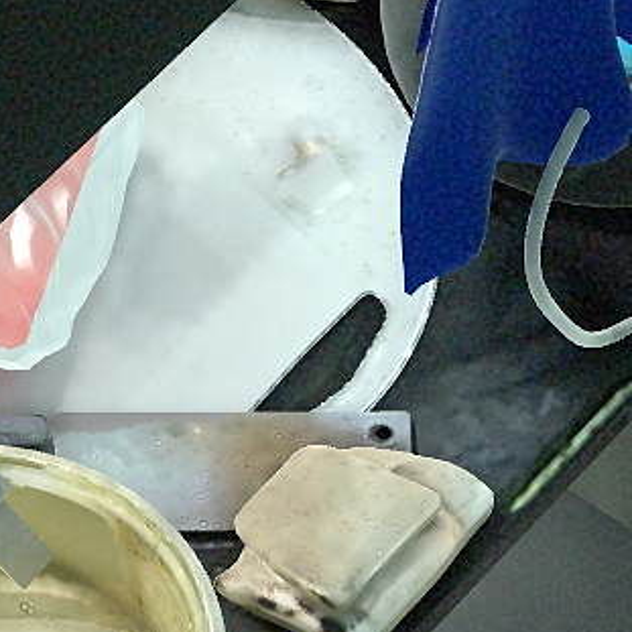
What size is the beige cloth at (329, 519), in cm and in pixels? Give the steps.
Physical size ~ 8.9 cm
Edges: (274, 475), (422, 595)
Apparent size = sqrt((422 - 274)**2 + (595 - 475)**2) = 191 px
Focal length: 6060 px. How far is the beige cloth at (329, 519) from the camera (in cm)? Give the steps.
Depth = focal length * physical size / apparent size = 6060 * 8.9 / 191 = 282.4 cm
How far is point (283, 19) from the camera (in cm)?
305.3
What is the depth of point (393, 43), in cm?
298.7
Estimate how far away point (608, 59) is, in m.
2.69
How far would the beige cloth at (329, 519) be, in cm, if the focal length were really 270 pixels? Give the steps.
Depth = focal length * physical size / apparent size = 270 * 8.9 / 191 = 12.6 cm
